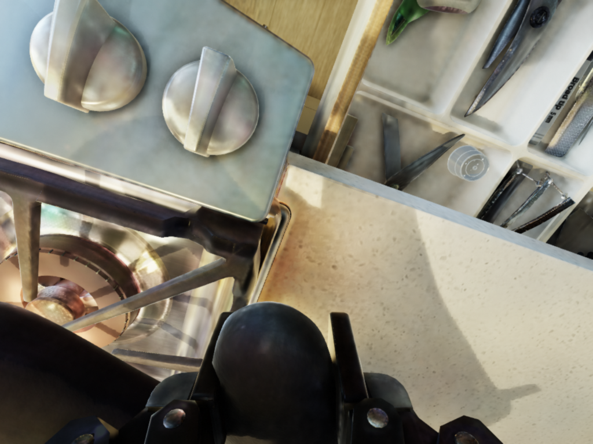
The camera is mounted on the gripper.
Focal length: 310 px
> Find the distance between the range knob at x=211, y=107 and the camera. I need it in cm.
16.1 cm
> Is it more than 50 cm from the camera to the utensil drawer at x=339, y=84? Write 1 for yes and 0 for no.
0
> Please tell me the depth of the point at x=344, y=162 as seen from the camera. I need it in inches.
14.4 in
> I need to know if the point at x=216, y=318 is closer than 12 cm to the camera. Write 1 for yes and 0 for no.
0
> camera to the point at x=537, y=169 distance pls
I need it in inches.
14.9 in
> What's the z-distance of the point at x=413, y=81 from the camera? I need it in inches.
13.2 in
